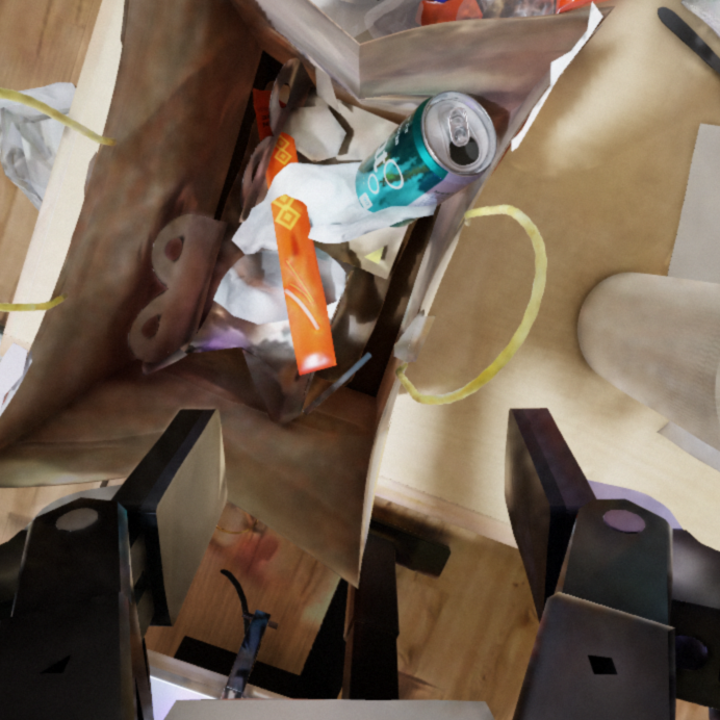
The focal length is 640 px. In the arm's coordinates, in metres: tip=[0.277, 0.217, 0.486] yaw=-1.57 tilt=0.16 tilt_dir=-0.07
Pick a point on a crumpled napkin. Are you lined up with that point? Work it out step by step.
Crumpled napkin: pixel (319, 193)
Going straight down, the gripper lands at: (381, 294)
Error right in the image ≈ -0.044 m
Error up in the image ≈ 0.079 m
Image right, in the arm's axes = (cos(yaw), sin(yaw)) = (cos(-1.57), sin(-1.57)) = (0.001, -1.000)
Image up, in the arm's axes = (-sin(yaw), cos(yaw)) = (1.000, 0.001)
Move = error right · image right + error up · image up = -0.044 · (0.001, -1.000) + 0.079 · (1.000, 0.001) = (0.079, 0.044) m
New position = tip + move = (0.277, 0.217) + (0.079, 0.044) = (0.356, 0.261) m
Length of the move = √(0.079² + 0.044²) = 0.090 m
Lined up (within 0.02 m)? 0.090 ≥ 0.02, so no
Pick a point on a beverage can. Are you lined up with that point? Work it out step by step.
Beverage can: pixel (411, 153)
Going straight down, the gripper lands at: (381, 294)
Error right in the image ≈ 0.019 m
Error up in the image ≈ 0.096 m
Image right, in the arm's axes = (cos(yaw), sin(yaw)) = (cos(-1.57), sin(-1.57)) = (0.001, -1.000)
Image up, in the arm's axes = (-sin(yaw), cos(yaw)) = (1.000, 0.001)
Move = error right · image right + error up · image up = 0.019 · (0.001, -1.000) + 0.096 · (1.000, 0.001) = (0.096, -0.019) m
New position = tip + move = (0.277, 0.217) + (0.096, -0.019) = (0.373, 0.198) m
Length of the move = √(0.096² + (-0.019)²) = 0.098 m
Lined up (within 0.02 m)? 0.098 ≥ 0.02, so no
